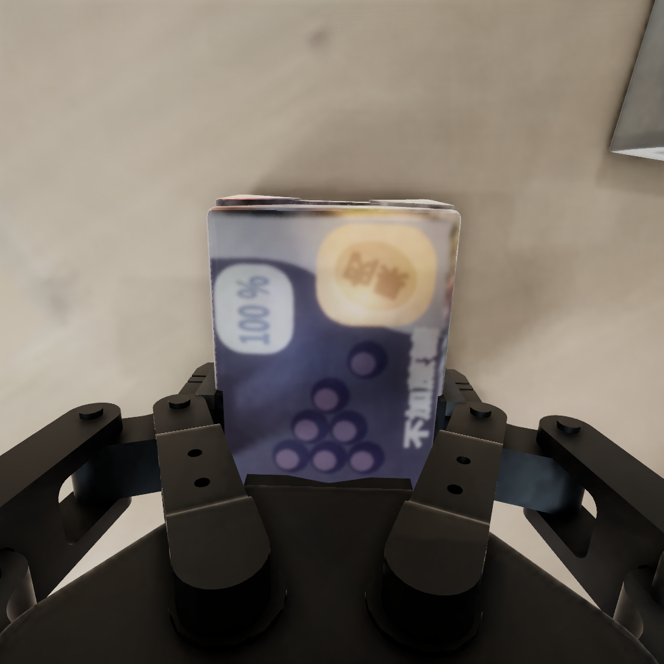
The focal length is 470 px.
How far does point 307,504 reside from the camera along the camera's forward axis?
0.081 m

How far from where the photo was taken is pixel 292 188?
144 millimetres

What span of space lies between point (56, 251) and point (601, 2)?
0.574 ft

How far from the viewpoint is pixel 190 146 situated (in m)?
0.140

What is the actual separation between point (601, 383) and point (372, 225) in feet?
0.367

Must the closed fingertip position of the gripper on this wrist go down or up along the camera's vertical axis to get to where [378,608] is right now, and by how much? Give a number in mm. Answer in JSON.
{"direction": "down", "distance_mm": 19}

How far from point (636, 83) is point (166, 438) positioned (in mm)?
153

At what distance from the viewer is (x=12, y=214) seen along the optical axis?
0.477 ft

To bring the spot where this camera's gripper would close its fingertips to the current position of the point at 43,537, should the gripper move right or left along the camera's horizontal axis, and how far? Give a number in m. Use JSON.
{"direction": "left", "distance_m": 0.052}

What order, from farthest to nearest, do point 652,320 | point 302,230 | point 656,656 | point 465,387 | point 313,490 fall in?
1. point 652,320
2. point 465,387
3. point 302,230
4. point 313,490
5. point 656,656

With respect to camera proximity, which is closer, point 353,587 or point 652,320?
point 353,587

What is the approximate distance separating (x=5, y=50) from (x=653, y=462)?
251 millimetres

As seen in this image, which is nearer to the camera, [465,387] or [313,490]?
[313,490]

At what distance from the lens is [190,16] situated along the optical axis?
0.426 ft

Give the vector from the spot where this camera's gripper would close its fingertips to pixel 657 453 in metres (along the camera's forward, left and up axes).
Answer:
(0.021, -0.121, -0.029)

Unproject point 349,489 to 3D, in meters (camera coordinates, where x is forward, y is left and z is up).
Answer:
(0.085, -0.003, -0.028)

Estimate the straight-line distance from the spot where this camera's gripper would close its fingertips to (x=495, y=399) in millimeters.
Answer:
60

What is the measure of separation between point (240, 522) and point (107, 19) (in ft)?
0.455

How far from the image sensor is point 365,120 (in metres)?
0.139

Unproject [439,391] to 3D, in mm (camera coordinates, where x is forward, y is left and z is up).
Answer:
(122, -28, -15)

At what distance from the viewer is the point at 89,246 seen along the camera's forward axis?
14.9cm

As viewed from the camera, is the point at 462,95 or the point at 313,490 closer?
the point at 313,490

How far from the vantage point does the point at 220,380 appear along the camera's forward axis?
0.395 ft

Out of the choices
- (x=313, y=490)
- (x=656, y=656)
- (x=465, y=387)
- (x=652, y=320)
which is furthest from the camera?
(x=652, y=320)

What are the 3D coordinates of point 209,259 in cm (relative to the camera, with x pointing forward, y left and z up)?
(11.2, 2.9, 1.7)

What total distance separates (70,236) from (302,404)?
0.304 ft

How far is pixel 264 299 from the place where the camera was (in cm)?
11.3
